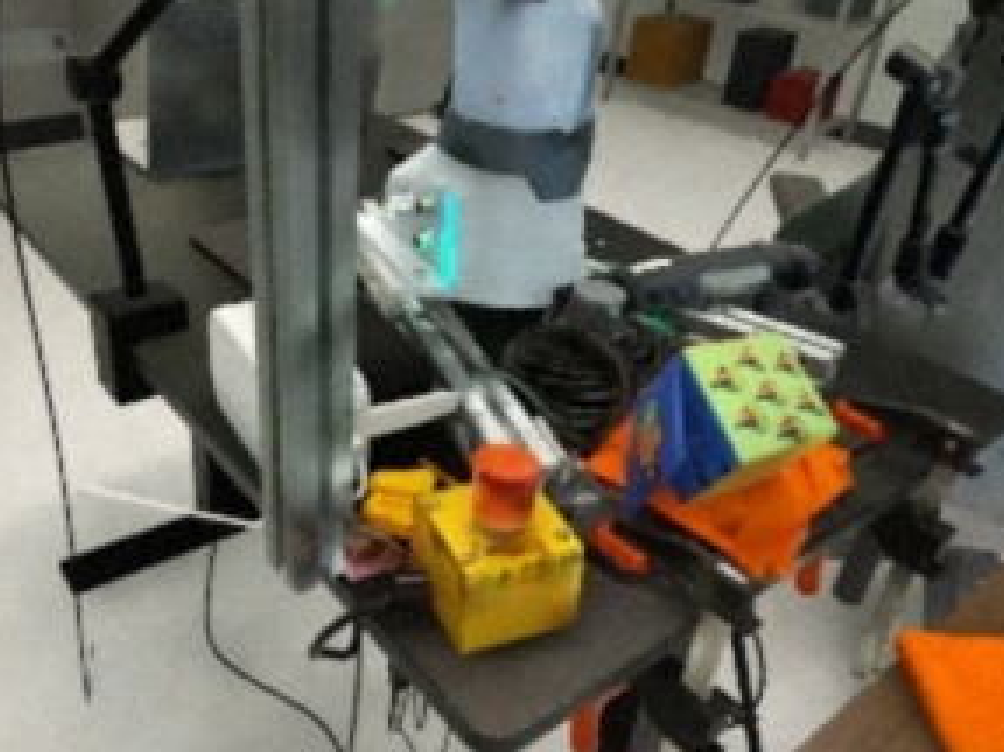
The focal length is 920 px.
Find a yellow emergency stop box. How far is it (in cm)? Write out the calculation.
Location: (477, 568)
Edges: (388, 572), (566, 525)
Span in the image = sqrt((566 - 388)^2 + (572 - 525)^2) = 184 px
True span: about 10.3 cm
Depth = focal length * true span / span in the image = 920 * 10.3 / 184 = 51.5 cm
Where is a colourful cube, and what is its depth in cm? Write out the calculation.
Location: (746, 396)
Edges: (630, 445), (811, 385)
Span in the image = sqrt((811 - 630)^2 + (445 - 385)^2) = 191 px
True span: about 11.5 cm
Depth = focal length * true span / span in the image = 920 * 11.5 / 191 = 55.4 cm
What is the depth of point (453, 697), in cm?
48.1
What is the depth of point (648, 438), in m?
0.575
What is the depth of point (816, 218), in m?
1.063
